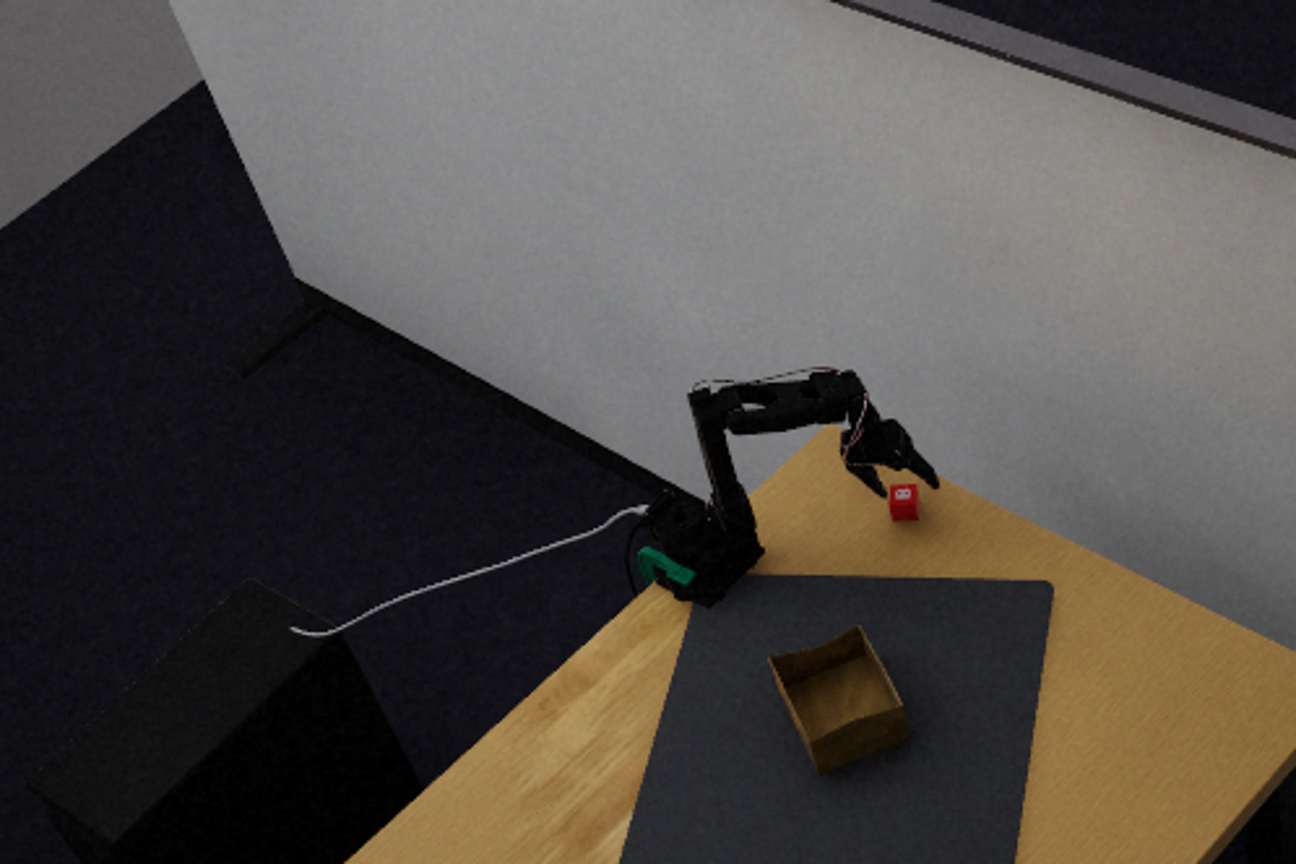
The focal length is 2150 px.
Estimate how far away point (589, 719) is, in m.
2.289
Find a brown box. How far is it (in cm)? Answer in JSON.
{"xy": [862, 703], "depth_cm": 222.4}
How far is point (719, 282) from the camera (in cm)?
296.0
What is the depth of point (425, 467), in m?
3.743
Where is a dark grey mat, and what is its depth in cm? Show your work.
Pixel: (750, 756)
Edges: (661, 716), (1033, 740)
Span in the image = √((1033 - 661)² + (740 - 716)²) = 373 px
Real span ≈ 39.3 cm
Distance = focal length · real span / span in the image = 2150 · 39.3 / 373 = 226.5 cm
